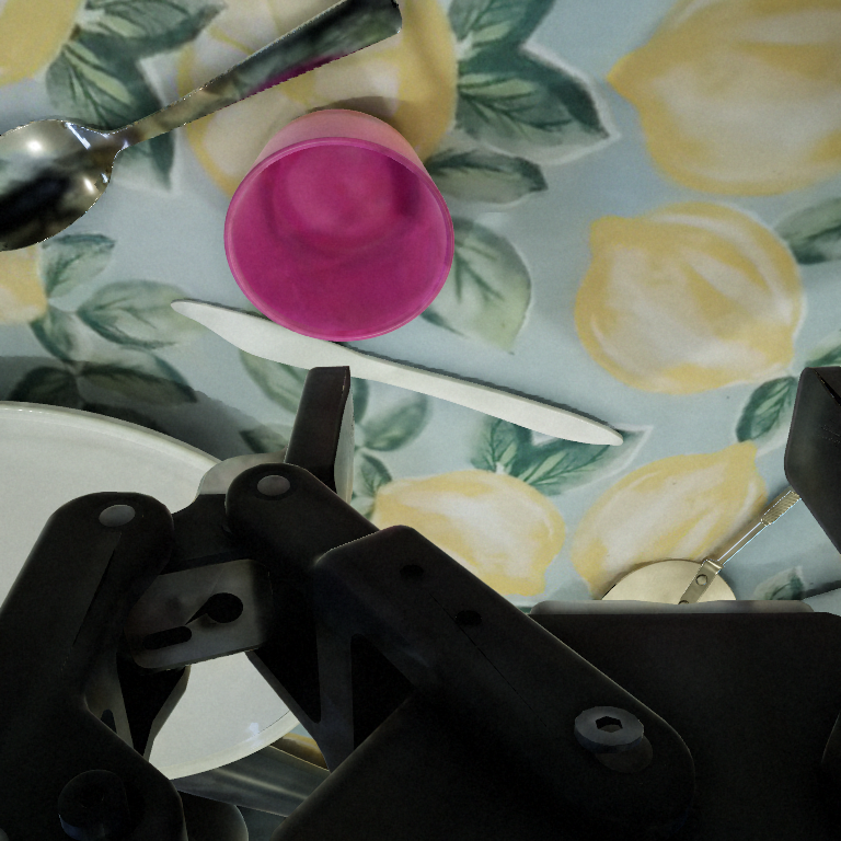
Q1. Which of these is nearer to the robot's fingertips: the pink cup or the thin white utensil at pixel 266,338?
A1. The pink cup.

Q2. Figure out the distance from the fingertips to the steel teaspoon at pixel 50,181.
A2. 16.4 cm away.

Q3. What direction, left or right, puts the gripper in line with the spot at pixel 626,160?
A3. Confirmed: right.

Q4. How far ahead of your fingertips is the spot at pixel 626,160, counting only the way the gripper faces?
A4. Approximately 11.4 cm.

Q5. Give the along-axis distance from the fingertip plane to the spot at pixel 87,127.
A5. Estimated 10.3 cm.

Q6. In the end effector's frame, what is the left/right and up/down move toward the spot at pixel 261,836?
A6. The move is 11.0 cm to the left and 36.9 cm down.

